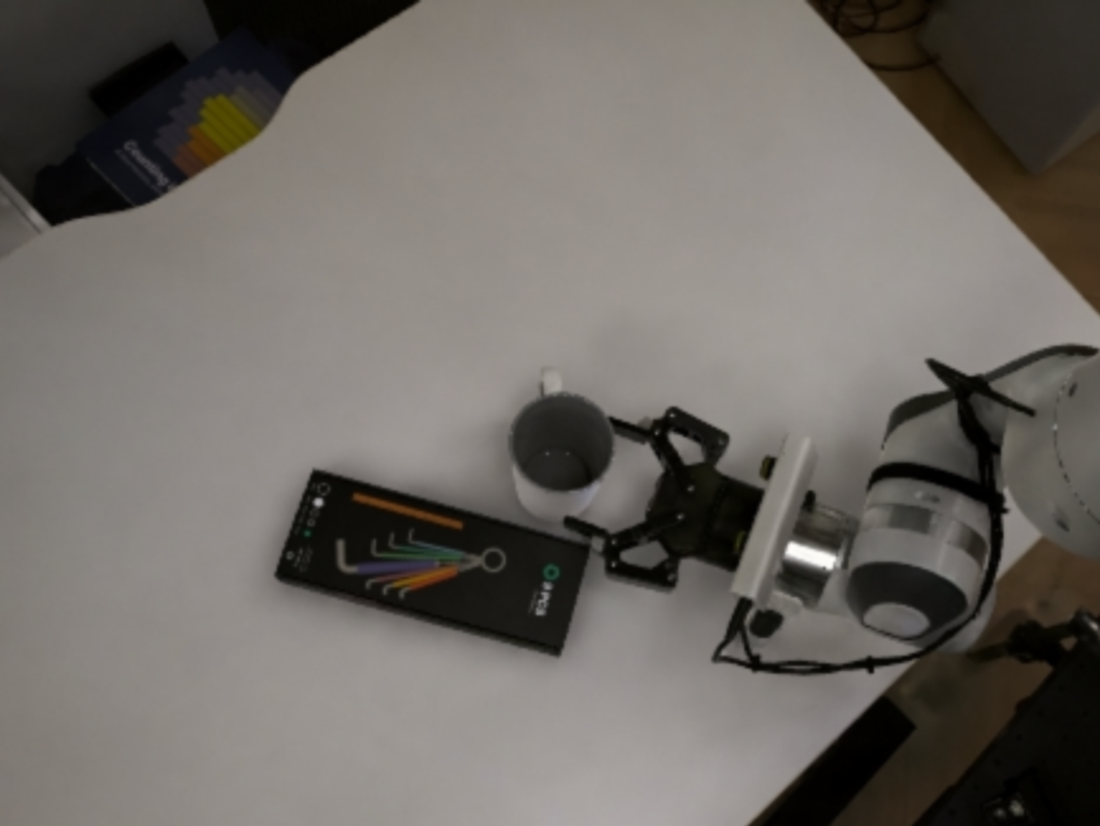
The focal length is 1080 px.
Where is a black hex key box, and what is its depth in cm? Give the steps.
Position in the image: (529, 593)
Edge pixels: (292, 524), (576, 601)
Size in the image = √((576 - 292)² + (601 - 524)²) = 294 px
Physical size ≈ 24.4 cm
Distance from the camera = focal length × physical size / size in the image = 1080 × 24.4 / 294 = 89.6 cm
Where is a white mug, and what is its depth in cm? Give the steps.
Position in the image: (557, 428)
Edge pixels: (513, 423), (606, 472)
Size in the image = √((606 - 513)² + (472 - 423)²) = 105 px
Physical size ≈ 8.3 cm
Distance from the camera = focal length × physical size / size in the image = 1080 × 8.3 / 105 = 85.4 cm
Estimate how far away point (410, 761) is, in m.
0.901
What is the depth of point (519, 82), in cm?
106.6
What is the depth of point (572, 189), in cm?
104.9
